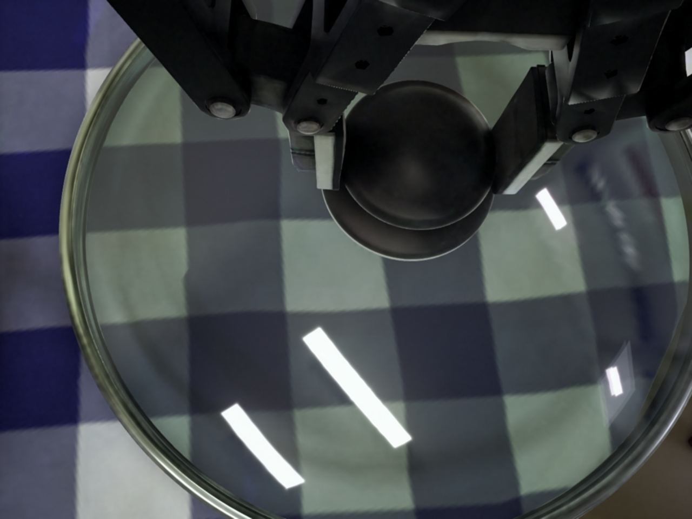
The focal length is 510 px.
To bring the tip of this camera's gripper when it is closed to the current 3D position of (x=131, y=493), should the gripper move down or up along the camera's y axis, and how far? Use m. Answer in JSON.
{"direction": "down", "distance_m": 0.122}

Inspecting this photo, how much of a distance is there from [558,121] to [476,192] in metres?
0.038

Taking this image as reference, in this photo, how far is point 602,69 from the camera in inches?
3.52

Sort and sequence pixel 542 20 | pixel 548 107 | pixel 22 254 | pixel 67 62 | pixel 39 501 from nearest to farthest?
pixel 542 20
pixel 548 107
pixel 39 501
pixel 22 254
pixel 67 62

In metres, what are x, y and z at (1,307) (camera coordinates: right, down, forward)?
(-0.144, 0.020, 0.215)

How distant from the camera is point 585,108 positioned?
11.0 centimetres

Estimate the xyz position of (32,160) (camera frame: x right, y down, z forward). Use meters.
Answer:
(-0.140, -0.044, 0.229)

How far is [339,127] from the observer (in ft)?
0.403

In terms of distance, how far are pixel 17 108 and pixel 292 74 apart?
188 millimetres

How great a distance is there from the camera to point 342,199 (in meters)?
0.167

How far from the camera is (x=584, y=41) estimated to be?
0.083 metres

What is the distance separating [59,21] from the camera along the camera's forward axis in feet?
0.803

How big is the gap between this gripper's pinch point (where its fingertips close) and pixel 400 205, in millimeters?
25

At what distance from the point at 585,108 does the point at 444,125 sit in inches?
1.71

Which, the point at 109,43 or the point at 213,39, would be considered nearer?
the point at 213,39

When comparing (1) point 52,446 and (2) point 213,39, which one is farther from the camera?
(1) point 52,446

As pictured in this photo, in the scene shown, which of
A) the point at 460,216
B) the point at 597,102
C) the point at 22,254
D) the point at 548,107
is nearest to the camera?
the point at 597,102

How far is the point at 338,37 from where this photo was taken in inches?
3.29

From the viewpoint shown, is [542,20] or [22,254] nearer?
[542,20]

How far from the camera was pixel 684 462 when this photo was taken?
0.941 meters

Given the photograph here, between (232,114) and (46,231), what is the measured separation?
0.510 ft

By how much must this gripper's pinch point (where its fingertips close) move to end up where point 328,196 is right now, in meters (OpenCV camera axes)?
(-0.027, 0.009, 0.001)

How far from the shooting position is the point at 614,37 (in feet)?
0.268

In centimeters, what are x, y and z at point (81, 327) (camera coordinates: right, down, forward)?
(-9.0, 2.3, 17.4)

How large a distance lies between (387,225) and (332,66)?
0.079 meters

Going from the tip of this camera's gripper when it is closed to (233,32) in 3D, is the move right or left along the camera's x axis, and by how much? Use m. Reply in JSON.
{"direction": "left", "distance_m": 0.045}
